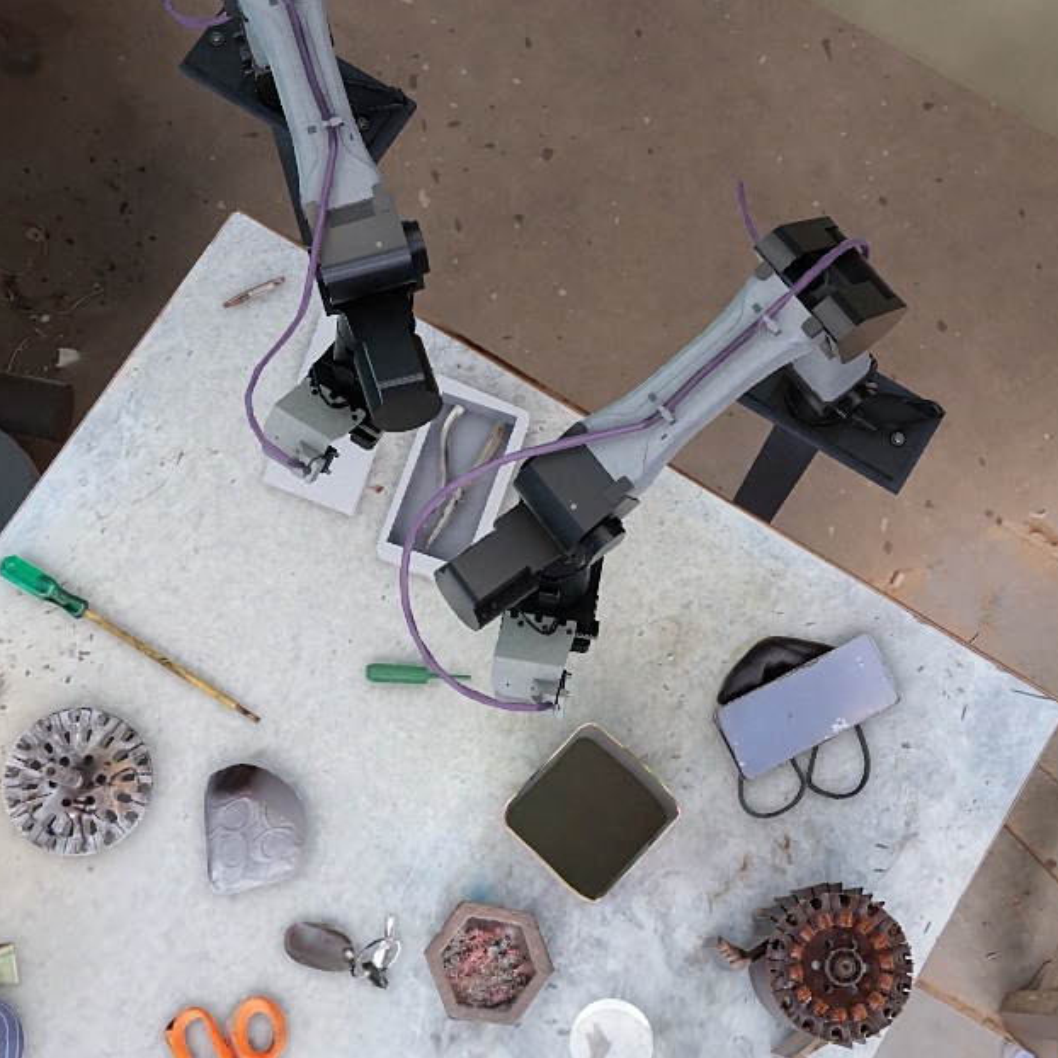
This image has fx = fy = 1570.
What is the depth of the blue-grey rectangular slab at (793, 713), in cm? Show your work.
Physical span ≈ 17.0 cm
Endpoints: (726, 747), (886, 666)
Apparent span = √((886 - 726)² + (747 - 666)²) = 179 px
Depth = focal length × physical span / apparent span = 1570 × 17.0 / 179 = 149.1 cm
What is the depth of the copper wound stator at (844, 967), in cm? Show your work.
Physical span ≈ 12.4 cm
Endpoints: (765, 967), (912, 967)
Apparent span = 912 - 765 = 147 px
Depth = focal length × physical span / apparent span = 1570 × 12.4 / 147 = 132.4 cm
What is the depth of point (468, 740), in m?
1.459
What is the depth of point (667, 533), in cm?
150.9
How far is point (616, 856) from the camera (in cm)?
143.9
